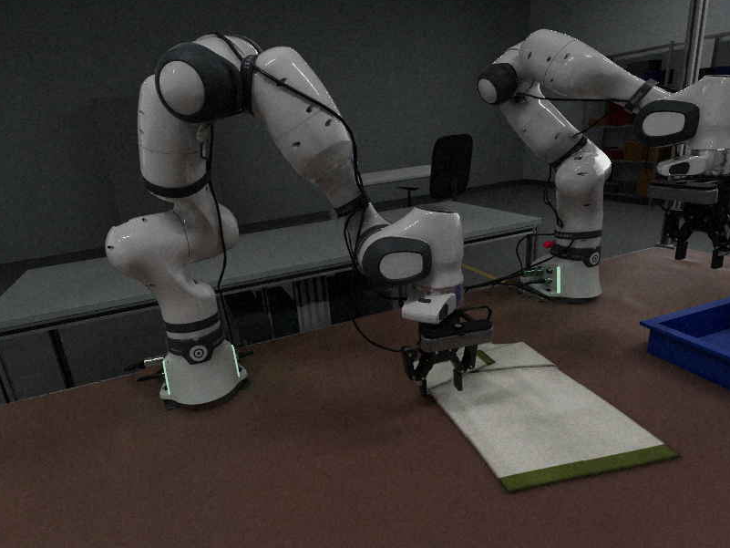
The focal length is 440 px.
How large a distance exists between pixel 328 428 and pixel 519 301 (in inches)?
29.47

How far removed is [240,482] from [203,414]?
0.221m

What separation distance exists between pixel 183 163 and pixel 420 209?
1.308ft

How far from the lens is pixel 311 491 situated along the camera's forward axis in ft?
2.226

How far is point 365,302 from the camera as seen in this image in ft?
6.775

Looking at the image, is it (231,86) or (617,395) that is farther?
(617,395)

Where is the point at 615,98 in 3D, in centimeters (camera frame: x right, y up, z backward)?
(56.6, 40.0, -105.5)

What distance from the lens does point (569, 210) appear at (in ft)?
3.980

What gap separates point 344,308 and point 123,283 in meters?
0.990

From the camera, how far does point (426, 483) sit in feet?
2.253

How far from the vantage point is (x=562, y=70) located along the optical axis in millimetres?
1012

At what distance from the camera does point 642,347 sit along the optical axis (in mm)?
1040

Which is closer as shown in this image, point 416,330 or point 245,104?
point 245,104

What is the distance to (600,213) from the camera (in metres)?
1.213

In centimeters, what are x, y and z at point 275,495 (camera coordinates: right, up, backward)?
(-14.1, -34.4, -67.2)

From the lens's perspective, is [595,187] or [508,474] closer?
[508,474]

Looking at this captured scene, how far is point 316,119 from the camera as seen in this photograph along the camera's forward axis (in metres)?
0.616
